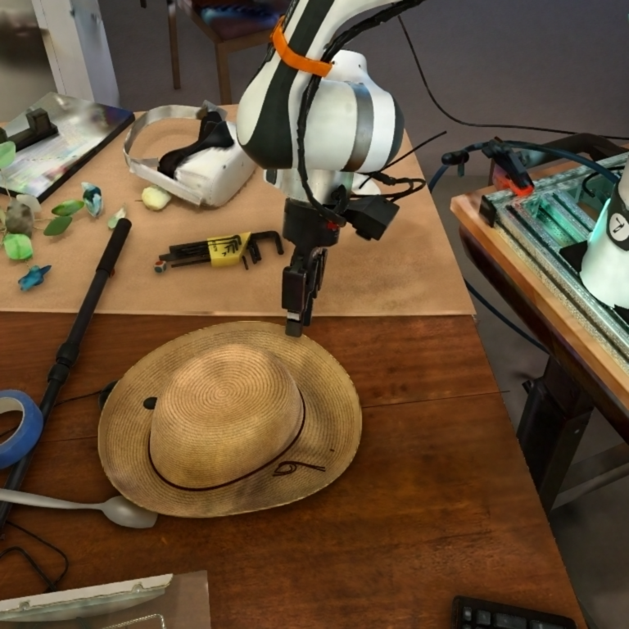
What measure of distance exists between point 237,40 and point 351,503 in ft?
6.540

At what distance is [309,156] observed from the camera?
2.655 ft

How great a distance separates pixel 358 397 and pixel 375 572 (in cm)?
22.6

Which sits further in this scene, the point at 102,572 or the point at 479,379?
the point at 479,379

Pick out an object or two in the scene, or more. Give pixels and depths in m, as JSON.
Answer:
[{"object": "vr headset", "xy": [209, 178], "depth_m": 1.264}, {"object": "colourful decoration", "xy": [18, 223], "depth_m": 1.236}, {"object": "silver spoon", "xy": [112, 509], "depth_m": 0.908}, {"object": "blue tape roll", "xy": [16, 402], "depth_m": 0.989}, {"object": "straw hat", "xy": [231, 414], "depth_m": 0.890}, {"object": "black rod", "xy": [71, 346], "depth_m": 1.068}]

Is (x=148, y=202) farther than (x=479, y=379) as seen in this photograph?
Yes

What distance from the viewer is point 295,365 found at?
1038 millimetres

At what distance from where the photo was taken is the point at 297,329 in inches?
39.17

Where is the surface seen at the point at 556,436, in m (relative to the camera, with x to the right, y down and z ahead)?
(0.371, 0.186, 1.171)

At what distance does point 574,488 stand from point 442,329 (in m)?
0.500

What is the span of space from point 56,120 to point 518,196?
895mm

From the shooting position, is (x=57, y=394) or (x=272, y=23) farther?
(x=272, y=23)

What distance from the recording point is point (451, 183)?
2657 mm

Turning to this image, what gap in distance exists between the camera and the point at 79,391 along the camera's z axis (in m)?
1.057

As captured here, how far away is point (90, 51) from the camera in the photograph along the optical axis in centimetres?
236.4

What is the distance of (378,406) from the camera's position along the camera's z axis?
103.5 cm

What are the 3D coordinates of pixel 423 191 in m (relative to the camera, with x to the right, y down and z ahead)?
(0.194, -0.219, 1.357)

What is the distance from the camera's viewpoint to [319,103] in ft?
2.591
